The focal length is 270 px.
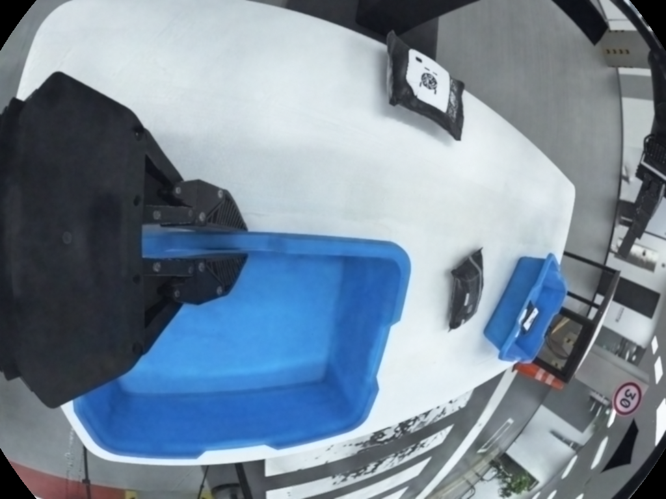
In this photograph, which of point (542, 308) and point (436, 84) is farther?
point (542, 308)

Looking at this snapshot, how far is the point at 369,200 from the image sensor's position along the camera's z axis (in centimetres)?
28.4

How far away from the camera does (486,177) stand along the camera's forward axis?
0.361 m

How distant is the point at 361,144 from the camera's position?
0.262 metres

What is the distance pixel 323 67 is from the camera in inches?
8.67

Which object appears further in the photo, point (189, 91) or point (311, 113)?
point (311, 113)

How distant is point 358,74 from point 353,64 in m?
0.012

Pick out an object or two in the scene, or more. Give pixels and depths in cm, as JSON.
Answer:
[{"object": "blue tray", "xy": [504, 330], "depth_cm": 44.0}, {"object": "black packet", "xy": [438, 93], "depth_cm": 24.0}]

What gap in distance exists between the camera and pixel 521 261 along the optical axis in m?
0.464

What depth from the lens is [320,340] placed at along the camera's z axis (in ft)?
1.012

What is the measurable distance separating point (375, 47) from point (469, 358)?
59.5 centimetres

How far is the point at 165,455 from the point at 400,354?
352 mm

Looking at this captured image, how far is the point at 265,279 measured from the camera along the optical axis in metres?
0.258

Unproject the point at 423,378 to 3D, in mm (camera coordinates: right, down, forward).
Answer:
(169, 243, 443)

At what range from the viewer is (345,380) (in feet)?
0.966

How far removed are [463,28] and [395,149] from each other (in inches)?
64.94

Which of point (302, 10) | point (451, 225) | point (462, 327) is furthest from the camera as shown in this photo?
point (302, 10)

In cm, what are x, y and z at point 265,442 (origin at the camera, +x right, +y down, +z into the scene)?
(-7.6, 21.4, 23.7)
